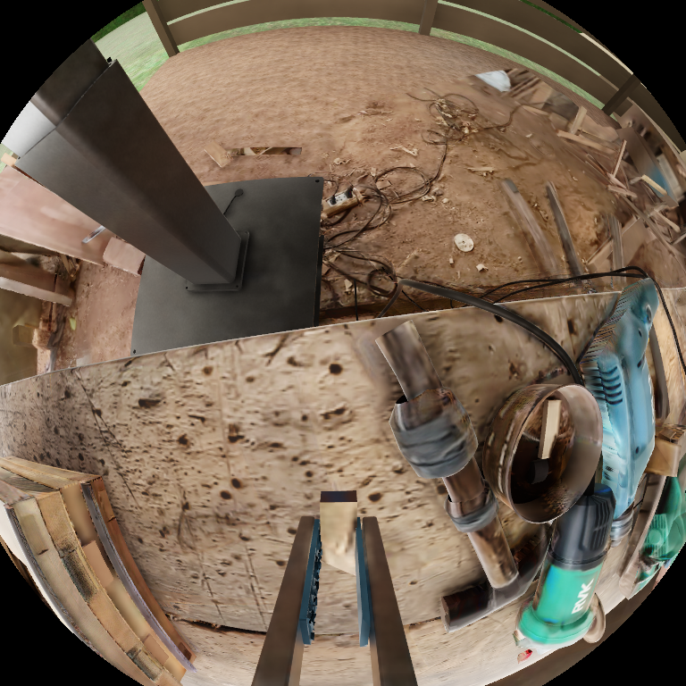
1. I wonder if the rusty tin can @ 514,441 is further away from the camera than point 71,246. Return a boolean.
false
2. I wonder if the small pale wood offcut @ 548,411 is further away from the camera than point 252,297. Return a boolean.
false
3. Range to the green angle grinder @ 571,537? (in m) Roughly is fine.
0.13 m
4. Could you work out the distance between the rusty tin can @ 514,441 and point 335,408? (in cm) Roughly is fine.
13 cm
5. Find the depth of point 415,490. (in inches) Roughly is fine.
7 in
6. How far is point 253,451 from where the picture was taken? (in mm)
185 mm
